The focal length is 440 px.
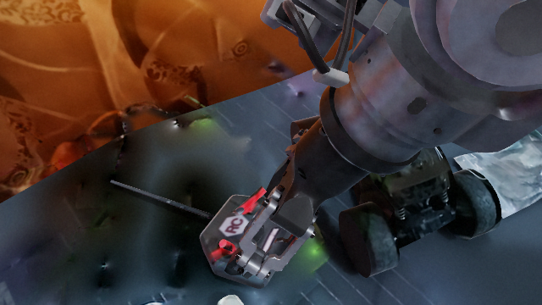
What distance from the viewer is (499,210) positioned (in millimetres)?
399

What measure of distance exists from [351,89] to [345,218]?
0.186 m

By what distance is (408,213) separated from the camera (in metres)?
0.386

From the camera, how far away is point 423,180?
38.2 centimetres

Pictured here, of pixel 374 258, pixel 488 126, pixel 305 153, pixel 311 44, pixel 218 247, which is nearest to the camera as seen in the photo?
pixel 311 44

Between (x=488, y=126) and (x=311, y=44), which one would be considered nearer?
(x=311, y=44)

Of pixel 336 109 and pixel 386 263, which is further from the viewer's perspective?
pixel 386 263

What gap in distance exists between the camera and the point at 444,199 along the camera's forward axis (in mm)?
391

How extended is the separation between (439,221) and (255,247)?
17.8 centimetres

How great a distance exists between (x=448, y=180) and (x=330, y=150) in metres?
0.172

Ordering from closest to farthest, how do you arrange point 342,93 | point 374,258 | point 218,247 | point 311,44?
point 311,44
point 342,93
point 374,258
point 218,247

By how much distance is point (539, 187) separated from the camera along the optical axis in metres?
0.464

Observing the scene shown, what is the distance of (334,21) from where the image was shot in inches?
8.75

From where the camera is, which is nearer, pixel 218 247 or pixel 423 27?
pixel 423 27

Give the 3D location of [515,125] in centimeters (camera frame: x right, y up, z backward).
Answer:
(12.3, 1.3, -22.3)

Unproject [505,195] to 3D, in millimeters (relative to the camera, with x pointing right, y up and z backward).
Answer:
(241, -44, -457)

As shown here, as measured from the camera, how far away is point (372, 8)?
9.19 inches

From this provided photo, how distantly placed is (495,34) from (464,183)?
265mm

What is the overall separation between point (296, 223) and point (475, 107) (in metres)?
0.136

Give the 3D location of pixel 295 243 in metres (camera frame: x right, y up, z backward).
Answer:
(0.017, -0.063, -0.309)

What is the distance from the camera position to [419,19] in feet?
0.642

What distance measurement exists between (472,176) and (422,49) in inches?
8.64

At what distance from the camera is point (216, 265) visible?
0.395 meters
